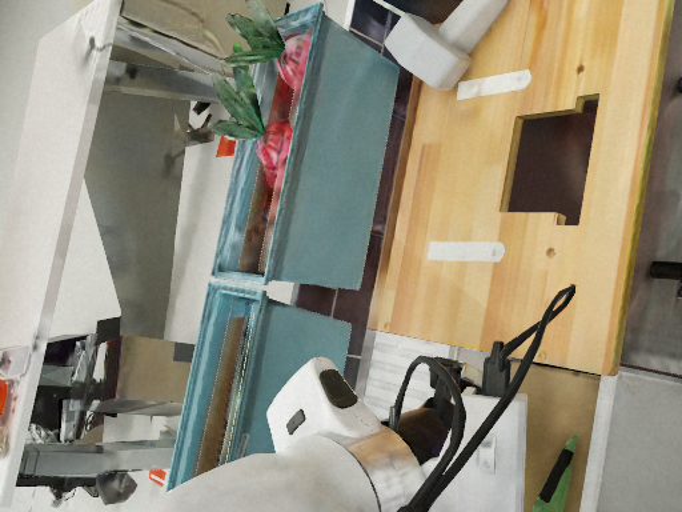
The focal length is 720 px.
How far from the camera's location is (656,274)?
0.591 metres

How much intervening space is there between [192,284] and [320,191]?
1781 millimetres

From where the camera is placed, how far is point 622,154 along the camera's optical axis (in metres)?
0.573

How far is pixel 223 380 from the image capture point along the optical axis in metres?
0.675

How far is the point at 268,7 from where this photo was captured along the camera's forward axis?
219.2 centimetres

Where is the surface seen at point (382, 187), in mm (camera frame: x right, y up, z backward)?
(45, 74, -771)

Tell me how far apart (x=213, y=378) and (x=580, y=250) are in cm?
36.1

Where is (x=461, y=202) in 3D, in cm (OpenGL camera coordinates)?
(11.7, 5.2, -69.7)

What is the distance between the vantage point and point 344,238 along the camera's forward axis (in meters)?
0.695

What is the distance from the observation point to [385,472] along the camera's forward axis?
424 mm

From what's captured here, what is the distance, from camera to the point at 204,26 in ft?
6.807

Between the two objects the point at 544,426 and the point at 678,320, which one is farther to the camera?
the point at 544,426

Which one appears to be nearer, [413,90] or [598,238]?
[598,238]

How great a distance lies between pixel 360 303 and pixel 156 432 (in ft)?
5.938

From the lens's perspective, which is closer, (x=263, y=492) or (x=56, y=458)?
(x=263, y=492)

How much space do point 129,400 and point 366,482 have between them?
163.0cm

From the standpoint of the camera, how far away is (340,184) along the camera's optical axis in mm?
687
